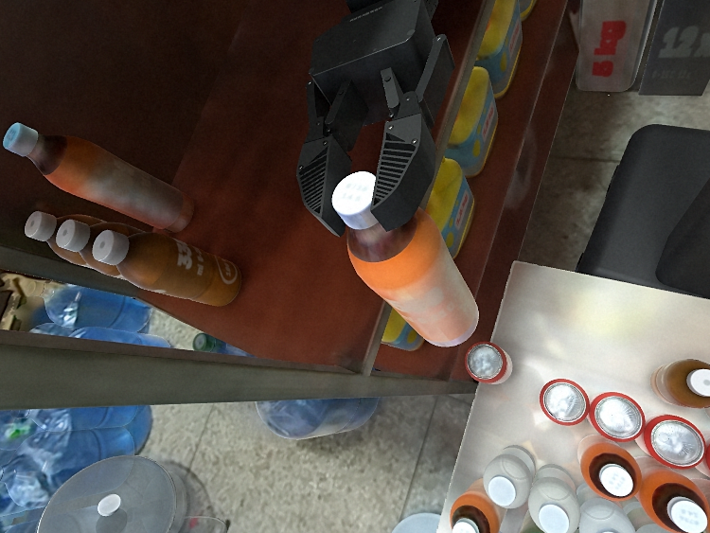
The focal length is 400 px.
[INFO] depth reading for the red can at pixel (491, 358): 63.8 cm
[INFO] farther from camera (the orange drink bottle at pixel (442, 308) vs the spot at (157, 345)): the spot at (157, 345)
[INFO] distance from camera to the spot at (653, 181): 95.8 cm
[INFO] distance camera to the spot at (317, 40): 28.6 cm
